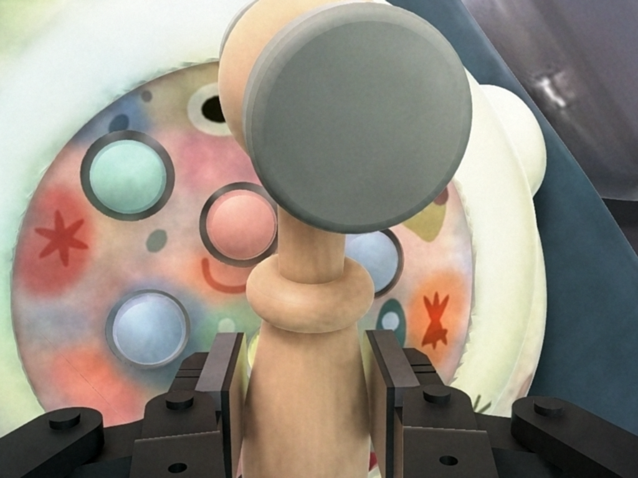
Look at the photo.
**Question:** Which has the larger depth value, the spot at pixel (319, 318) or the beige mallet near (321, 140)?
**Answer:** the spot at pixel (319, 318)

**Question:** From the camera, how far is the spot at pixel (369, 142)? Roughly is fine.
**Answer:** 9 centimeters

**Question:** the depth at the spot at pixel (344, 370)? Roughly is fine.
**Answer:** 14 centimeters

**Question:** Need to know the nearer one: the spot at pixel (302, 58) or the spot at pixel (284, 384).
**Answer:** the spot at pixel (302, 58)

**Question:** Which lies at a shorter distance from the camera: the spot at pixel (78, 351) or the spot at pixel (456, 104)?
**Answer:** the spot at pixel (456, 104)

